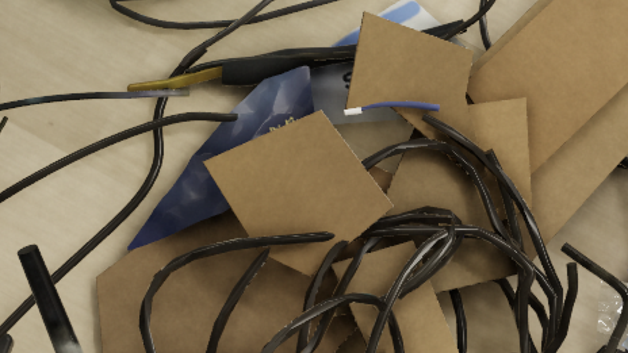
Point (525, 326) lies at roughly 1194 millimetres from the camera.
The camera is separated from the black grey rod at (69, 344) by 1042 millimetres.
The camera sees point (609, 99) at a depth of 1238 millimetres.
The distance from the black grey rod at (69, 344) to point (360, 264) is 212 millimetres.
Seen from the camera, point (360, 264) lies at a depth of 1187 millimetres.
